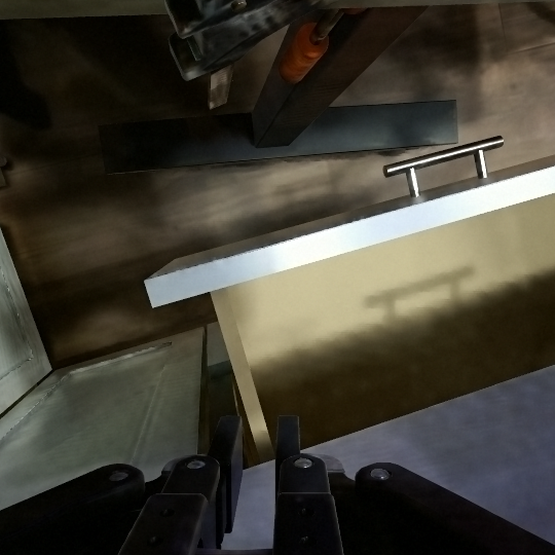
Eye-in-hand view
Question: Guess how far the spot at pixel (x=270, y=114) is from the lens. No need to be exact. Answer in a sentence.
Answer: The depth is 27 inches.

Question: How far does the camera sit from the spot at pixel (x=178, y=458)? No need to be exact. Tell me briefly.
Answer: Somewhere near 5 inches.

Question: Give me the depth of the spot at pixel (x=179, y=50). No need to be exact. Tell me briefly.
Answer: About 9 inches from the camera.

